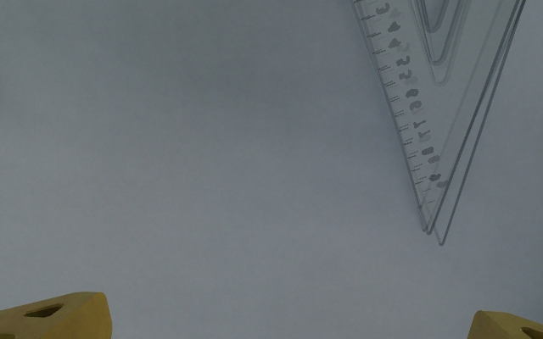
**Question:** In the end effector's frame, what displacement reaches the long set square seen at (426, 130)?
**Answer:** right 1.6 inches, up 1.0 inches and forward 2.0 inches

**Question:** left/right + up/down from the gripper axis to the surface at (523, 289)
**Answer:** right 3.7 inches and down 1.7 inches

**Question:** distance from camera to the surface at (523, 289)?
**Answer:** ~6.4 inches

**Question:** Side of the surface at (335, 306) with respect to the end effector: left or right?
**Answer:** right

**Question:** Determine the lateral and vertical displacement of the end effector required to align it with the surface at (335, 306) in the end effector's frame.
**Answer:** right 0.8 inches and down 2.2 inches

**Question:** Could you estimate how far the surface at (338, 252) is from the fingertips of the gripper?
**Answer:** ~2.7 inches

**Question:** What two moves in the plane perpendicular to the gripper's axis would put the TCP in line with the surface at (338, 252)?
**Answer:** right 0.8 inches and down 1.1 inches

